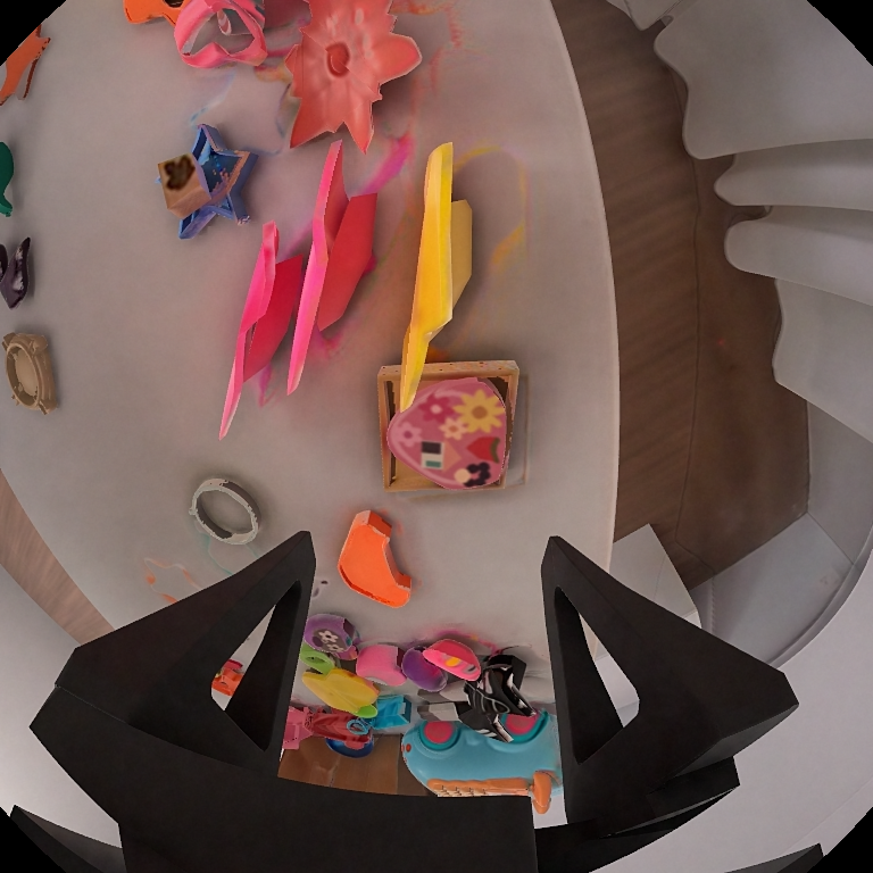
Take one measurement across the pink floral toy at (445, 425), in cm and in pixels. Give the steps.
Real size ≈ 5.4 cm
Endpoints: (379, 427), (512, 424)
Apparent size = √((512 - 379)² + (427 - 424)²) = 133 px
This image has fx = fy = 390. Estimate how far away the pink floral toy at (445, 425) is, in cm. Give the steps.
Depth = focal length × real size / apparent size = 390 × 5.4 / 133 = 15.8 cm
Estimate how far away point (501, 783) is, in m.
0.248
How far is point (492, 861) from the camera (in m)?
0.023
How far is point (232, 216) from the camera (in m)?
0.120
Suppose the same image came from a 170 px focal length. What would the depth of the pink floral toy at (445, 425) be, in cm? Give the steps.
Depth = focal length × real size / apparent size = 170 × 5.4 / 133 = 6.9 cm
